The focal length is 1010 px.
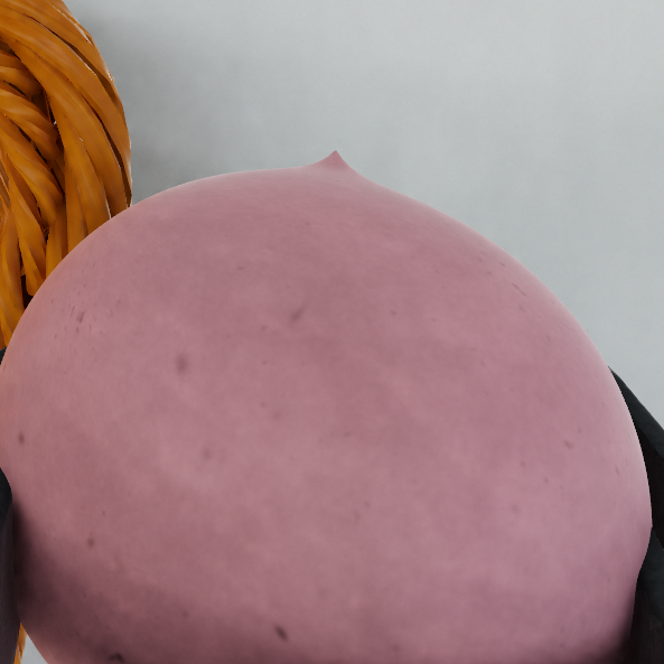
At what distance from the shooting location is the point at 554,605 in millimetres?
83

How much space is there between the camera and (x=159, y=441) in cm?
8.4

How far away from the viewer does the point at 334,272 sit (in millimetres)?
87

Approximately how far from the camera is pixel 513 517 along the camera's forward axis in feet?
0.27

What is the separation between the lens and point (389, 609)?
0.08 m

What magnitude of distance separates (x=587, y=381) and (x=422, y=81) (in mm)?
140

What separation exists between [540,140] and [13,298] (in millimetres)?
131

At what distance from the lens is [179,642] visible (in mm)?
84

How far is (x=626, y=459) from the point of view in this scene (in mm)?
92

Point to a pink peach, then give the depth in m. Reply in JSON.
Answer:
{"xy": [353, 457], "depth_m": 0.080}

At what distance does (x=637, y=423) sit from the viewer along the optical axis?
0.11m

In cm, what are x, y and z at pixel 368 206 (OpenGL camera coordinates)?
(0.3, 1.2, -9.6)

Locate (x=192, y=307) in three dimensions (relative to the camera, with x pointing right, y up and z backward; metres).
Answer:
(-0.012, 0.002, -0.086)
